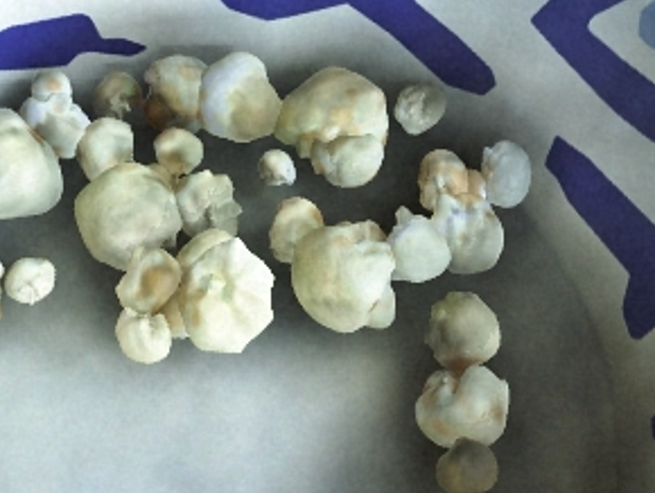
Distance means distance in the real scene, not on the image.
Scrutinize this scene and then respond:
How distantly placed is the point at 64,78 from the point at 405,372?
59 millimetres

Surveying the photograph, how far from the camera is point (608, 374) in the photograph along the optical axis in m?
0.17

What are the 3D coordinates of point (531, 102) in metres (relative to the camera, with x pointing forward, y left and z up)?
(0.173, -0.026, 0.018)

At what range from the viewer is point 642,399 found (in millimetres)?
162

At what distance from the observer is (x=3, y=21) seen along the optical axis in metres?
0.18

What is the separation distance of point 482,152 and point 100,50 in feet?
0.18

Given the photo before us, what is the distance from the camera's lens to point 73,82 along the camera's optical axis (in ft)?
0.60

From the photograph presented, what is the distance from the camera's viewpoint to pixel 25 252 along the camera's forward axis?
178 millimetres

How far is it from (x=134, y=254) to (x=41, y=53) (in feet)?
0.11

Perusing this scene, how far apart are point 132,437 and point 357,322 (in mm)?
31

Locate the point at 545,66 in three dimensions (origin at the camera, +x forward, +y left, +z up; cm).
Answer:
(16.9, -2.7, 2.2)

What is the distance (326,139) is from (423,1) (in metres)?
0.02

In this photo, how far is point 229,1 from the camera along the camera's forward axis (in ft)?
0.60

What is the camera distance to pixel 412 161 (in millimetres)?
185

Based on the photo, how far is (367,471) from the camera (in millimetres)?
163

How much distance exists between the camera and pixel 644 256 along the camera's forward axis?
163 millimetres

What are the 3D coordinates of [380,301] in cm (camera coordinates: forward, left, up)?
(16.9, -0.7, -0.7)
